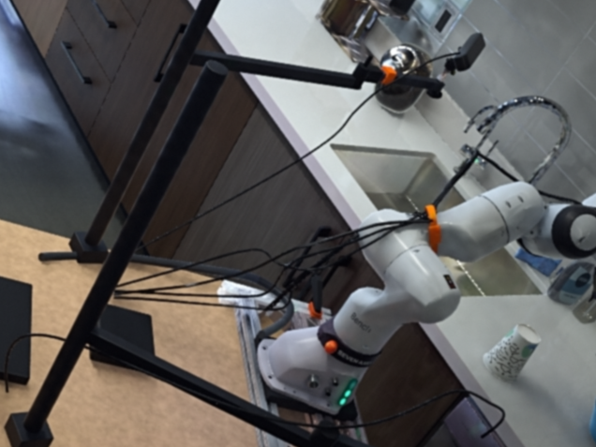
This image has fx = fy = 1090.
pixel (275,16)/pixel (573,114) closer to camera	Pixel (573,114)
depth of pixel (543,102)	2.80 meters
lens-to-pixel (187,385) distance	1.70 meters
